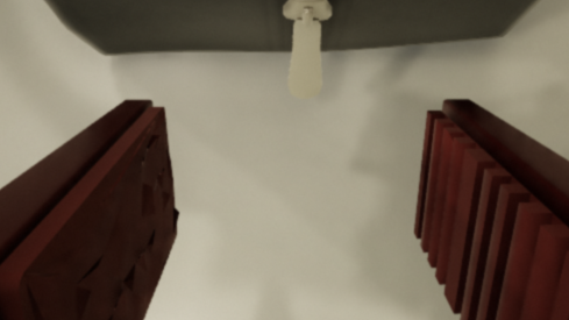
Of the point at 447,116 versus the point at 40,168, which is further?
the point at 447,116

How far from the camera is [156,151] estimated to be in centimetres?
6.6

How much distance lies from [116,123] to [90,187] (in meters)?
0.02

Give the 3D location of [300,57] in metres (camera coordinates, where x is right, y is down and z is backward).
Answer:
(0.003, -0.021, -0.101)

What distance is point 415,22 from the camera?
0.12 m

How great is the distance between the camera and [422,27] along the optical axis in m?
0.12

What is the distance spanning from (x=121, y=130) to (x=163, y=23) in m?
0.06

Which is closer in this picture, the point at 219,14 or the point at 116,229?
the point at 116,229

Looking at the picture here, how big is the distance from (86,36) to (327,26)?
0.192ft

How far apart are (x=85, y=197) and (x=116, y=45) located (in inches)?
3.81

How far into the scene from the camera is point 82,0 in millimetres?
105

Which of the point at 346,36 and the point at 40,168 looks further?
the point at 346,36

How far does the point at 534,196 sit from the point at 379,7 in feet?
0.23

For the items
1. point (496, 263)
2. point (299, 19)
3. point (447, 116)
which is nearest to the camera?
point (496, 263)

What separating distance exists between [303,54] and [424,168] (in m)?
0.04

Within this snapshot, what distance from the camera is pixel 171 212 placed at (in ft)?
0.24

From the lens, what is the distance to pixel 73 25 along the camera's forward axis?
116 mm

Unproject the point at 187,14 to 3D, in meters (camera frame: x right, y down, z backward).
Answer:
(-0.021, -0.032, -0.110)

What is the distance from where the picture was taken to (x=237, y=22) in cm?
11.3

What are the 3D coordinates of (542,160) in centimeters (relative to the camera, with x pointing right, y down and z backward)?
(2.6, 0.0, -4.9)

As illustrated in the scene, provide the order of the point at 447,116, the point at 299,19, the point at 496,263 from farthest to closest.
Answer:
the point at 299,19 → the point at 447,116 → the point at 496,263

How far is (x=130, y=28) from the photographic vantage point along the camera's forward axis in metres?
0.12

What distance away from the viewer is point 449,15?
117 millimetres
